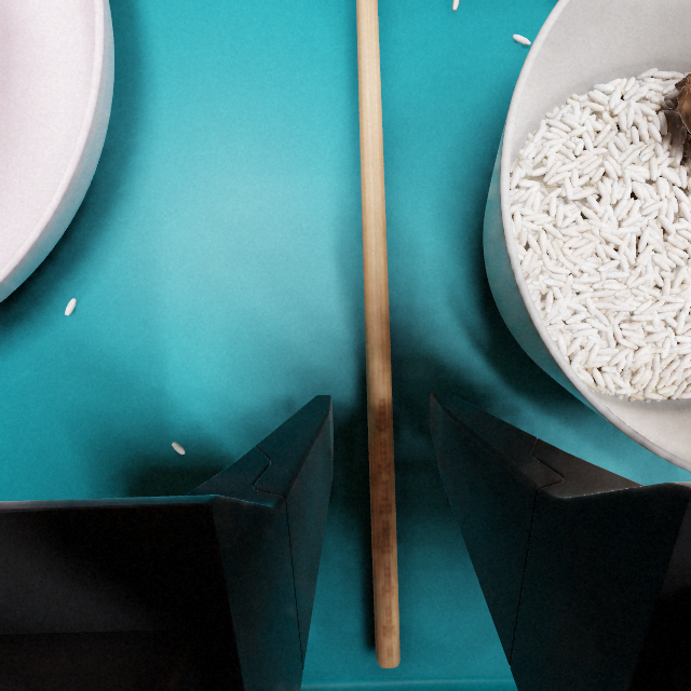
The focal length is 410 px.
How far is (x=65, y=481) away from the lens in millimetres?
127

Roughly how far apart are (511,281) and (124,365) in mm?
112

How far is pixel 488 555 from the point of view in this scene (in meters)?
0.076

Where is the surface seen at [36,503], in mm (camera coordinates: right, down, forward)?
(-27, 14, 37)

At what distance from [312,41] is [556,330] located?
0.113 m

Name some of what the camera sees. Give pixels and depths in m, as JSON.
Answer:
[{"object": "wooden chopstick", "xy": [365, 43], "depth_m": 0.120}, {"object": "white grey bowl", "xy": [597, 27], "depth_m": 0.098}, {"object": "white rice", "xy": [631, 346], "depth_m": 0.113}]

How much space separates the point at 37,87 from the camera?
12.3 cm

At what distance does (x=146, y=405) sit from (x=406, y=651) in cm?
11.0

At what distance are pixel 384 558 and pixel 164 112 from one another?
5.85 inches

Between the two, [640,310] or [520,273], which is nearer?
[520,273]

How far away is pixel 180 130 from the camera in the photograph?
0.127 metres

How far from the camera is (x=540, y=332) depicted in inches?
3.06

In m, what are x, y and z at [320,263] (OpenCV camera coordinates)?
(-0.008, -0.025, 0.126)

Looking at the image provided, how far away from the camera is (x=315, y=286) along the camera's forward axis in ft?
0.414

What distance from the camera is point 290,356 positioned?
12.6 centimetres

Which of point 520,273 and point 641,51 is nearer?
point 520,273

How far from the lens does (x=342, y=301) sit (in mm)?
126
